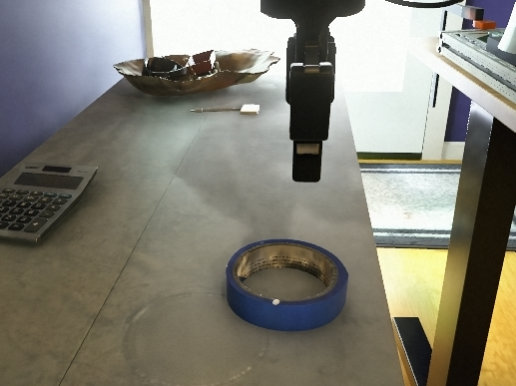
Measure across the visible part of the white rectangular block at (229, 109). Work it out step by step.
Real size ≈ 10.5 cm
Endpoints: (194, 109), (259, 109)
Size in the image = 259 − 194 = 65 px
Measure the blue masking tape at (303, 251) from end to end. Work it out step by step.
Real size ≈ 9.0 cm
Endpoints: (226, 285), (347, 285)
Size in the image = 347 − 226 = 121 px
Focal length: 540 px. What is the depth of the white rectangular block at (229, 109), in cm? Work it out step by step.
Distance from the camera = focal length × real size / size in the image = 540 × 10.5 / 65 = 87.2 cm
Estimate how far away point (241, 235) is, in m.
0.53
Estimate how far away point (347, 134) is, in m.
0.77
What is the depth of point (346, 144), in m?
0.73
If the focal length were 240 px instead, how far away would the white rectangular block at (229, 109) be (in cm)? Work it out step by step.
Distance from the camera = focal length × real size / size in the image = 240 × 10.5 / 65 = 38.8 cm
